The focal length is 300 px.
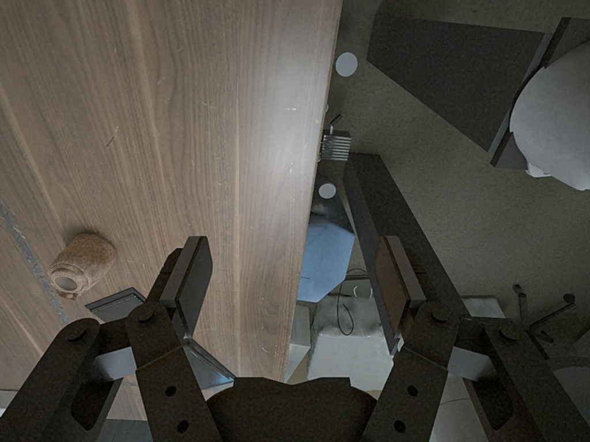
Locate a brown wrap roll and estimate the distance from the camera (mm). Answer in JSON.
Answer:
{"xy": [68, 282], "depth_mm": 462}

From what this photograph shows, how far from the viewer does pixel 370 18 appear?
3.430 feet

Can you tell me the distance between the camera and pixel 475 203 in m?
1.483

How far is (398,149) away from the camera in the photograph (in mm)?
1322

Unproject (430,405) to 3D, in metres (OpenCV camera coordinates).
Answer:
(0.031, 0.042, 0.069)

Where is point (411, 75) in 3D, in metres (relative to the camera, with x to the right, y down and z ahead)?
(0.266, -0.332, 0.690)

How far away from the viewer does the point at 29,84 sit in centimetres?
36.1

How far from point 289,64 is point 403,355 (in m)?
0.347

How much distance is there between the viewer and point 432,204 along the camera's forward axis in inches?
58.52

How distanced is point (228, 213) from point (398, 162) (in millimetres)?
1084

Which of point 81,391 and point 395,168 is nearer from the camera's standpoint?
point 81,391

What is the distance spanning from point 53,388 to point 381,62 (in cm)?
105.6

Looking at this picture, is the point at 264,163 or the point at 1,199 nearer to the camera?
the point at 264,163

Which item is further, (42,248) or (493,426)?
(42,248)

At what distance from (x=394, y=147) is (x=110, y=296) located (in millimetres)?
1174

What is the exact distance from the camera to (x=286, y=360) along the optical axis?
2.333 feet

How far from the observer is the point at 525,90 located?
0.356 meters

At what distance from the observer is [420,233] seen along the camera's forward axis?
0.867 meters
